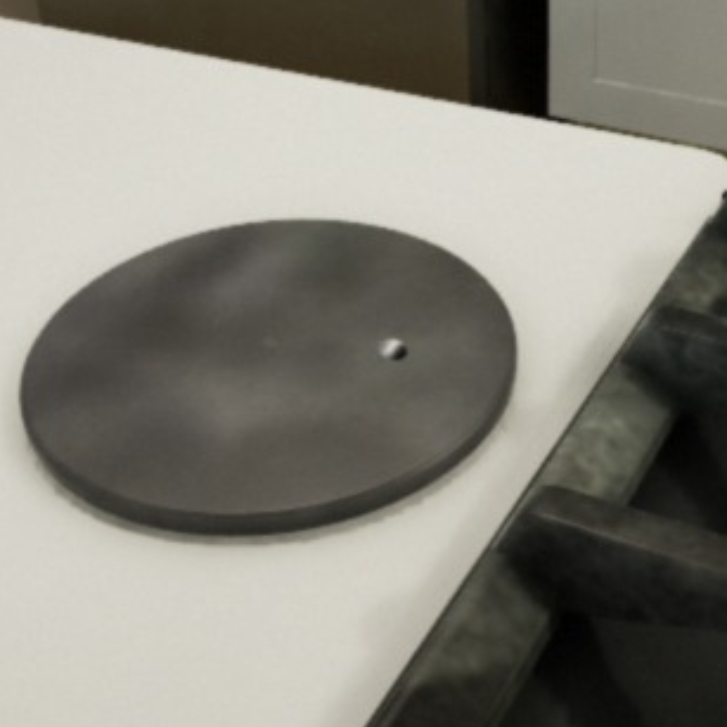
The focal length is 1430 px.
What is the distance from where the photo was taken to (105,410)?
0.31 meters

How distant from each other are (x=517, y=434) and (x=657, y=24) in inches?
67.65

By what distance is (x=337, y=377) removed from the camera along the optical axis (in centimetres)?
31.0

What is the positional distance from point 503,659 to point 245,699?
0.05 meters

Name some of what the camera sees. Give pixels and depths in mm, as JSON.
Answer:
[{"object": "burner cap", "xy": [190, 399], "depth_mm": 307}]

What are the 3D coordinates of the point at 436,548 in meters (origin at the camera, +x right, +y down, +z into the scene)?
(0.014, 0.035, 0.276)

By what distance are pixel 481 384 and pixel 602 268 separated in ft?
0.20

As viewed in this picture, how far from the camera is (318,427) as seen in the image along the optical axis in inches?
11.69

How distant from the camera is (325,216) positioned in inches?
14.79

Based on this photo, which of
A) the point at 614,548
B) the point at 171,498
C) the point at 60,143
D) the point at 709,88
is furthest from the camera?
the point at 709,88

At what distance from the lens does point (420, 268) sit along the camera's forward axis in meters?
0.34

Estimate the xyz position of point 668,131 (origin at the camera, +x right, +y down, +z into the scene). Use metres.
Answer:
(0.430, -0.327, 1.984)

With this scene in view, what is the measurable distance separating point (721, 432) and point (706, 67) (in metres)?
1.71

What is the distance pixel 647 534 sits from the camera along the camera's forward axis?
235 millimetres

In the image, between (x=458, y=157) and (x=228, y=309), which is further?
(x=458, y=157)

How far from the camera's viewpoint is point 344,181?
390 mm

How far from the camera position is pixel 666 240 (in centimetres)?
35.5

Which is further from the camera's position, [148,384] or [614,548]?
[148,384]
